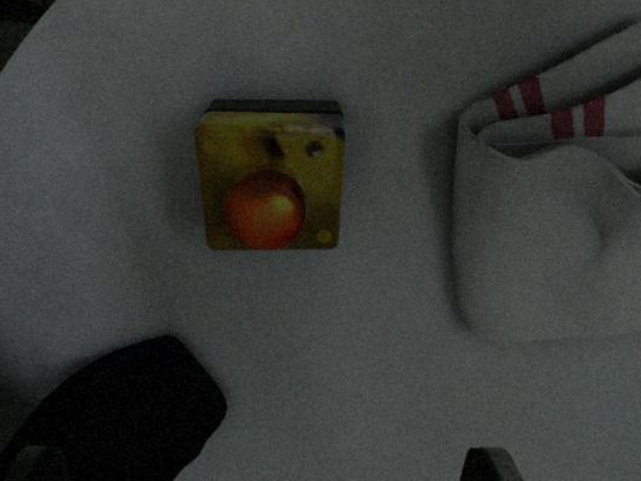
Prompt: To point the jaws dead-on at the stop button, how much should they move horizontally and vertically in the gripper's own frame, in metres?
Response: 0.002 m to the right and 0.015 m up

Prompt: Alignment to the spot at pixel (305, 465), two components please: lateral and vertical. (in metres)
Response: 0.032 m to the right and 0.296 m down

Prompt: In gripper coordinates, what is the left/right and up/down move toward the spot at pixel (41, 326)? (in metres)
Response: 0.168 m to the left and 0.136 m down

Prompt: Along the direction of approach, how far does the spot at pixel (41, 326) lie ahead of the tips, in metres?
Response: 0.185 m

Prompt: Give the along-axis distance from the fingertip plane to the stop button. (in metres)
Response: 0.101 m

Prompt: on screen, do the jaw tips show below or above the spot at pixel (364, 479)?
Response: above

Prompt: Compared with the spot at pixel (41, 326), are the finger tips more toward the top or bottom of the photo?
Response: bottom

